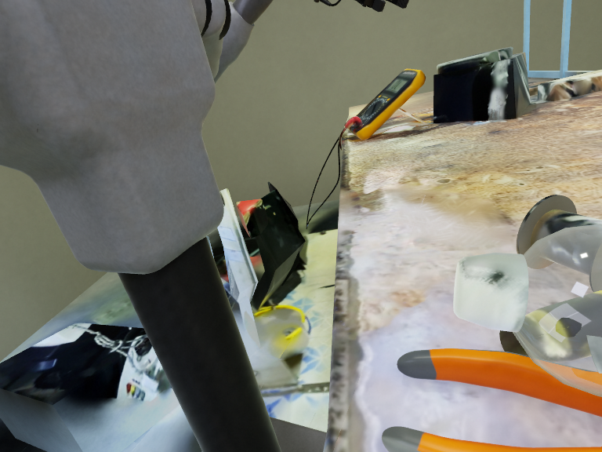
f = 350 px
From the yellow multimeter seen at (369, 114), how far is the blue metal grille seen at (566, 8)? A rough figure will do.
roughly 0.62 m
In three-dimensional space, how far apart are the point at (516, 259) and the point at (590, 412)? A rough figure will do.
roughly 0.07 m
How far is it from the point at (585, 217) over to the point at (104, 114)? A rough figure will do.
roughly 0.39 m
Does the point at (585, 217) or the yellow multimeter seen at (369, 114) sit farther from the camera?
the yellow multimeter seen at (369, 114)
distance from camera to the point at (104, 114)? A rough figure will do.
roughly 0.34 m
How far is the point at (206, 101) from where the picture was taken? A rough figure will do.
roughly 0.47 m
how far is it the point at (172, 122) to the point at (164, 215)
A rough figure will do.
roughly 0.11 m
